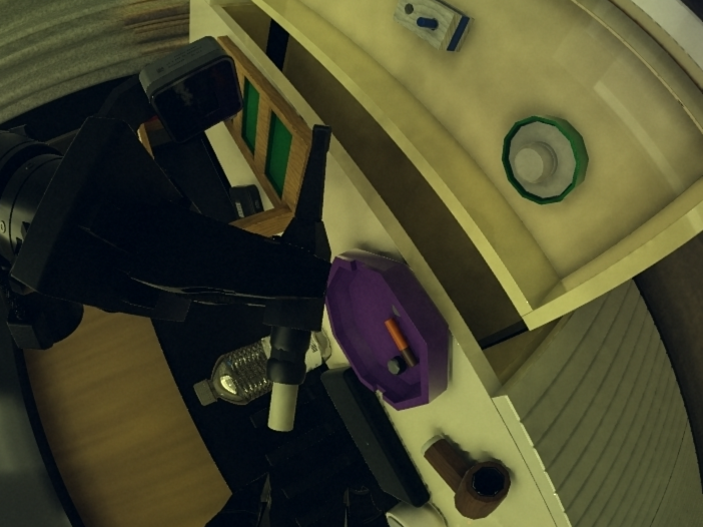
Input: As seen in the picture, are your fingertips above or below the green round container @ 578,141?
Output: below
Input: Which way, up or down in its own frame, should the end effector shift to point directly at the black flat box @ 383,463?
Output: down
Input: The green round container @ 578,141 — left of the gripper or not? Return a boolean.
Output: false
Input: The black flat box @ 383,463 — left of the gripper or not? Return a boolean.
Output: false
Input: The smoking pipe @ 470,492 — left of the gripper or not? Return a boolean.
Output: false
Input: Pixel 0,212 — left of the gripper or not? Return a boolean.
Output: true
